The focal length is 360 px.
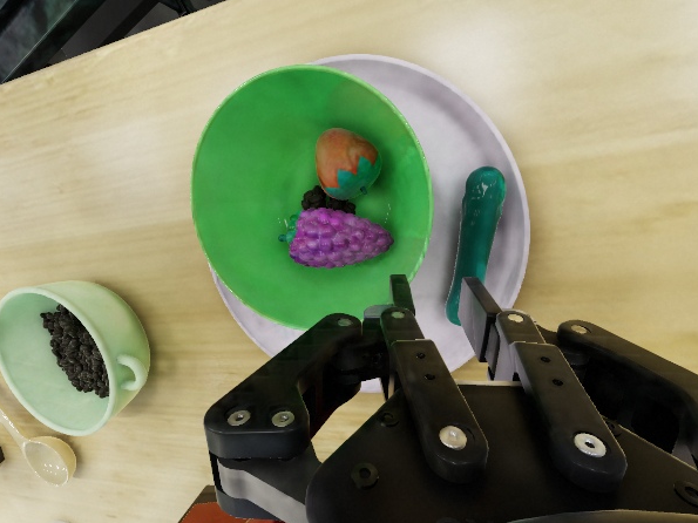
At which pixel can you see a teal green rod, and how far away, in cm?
(473, 251), 23.6 cm

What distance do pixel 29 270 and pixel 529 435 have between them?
51.6 cm

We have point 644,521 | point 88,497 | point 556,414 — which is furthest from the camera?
point 88,497

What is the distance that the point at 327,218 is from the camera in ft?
0.814

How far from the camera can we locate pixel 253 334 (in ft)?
1.023

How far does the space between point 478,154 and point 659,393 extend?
0.184m

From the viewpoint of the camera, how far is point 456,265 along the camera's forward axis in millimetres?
248

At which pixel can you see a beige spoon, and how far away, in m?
(52, 467), 0.474 m

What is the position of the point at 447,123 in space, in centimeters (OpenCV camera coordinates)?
(6.7, -9.3, 24.4)

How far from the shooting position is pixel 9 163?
38.0 centimetres

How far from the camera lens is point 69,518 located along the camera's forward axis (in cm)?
50.8

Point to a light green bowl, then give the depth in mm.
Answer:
(54,403), 394 mm

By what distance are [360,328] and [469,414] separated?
1.91 inches

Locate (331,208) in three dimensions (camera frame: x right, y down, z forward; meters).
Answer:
(-0.013, -0.039, 0.269)

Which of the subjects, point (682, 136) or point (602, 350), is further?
point (682, 136)

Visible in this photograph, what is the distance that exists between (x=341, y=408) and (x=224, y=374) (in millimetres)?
123

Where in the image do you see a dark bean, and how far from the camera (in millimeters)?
(66, 328), 377 millimeters

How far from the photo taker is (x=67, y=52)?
0.830 m

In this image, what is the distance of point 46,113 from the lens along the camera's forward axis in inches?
13.77

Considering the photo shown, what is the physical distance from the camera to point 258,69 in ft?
0.912

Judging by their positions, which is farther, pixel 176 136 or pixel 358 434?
pixel 176 136
